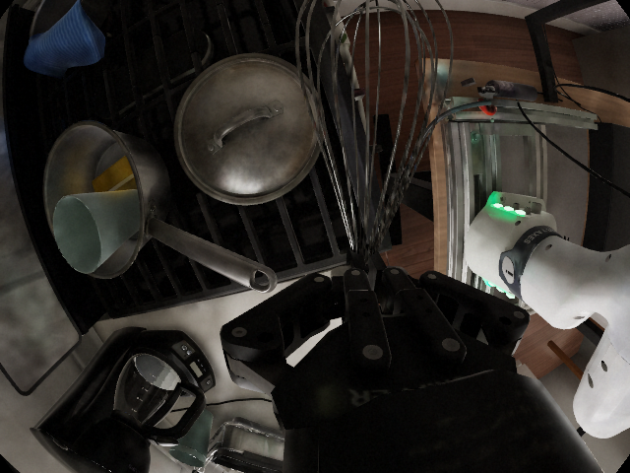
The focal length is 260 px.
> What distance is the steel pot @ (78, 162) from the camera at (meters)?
0.257 m
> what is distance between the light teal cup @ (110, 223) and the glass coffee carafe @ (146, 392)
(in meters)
0.314 m
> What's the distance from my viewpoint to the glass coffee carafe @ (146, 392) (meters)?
0.334 m
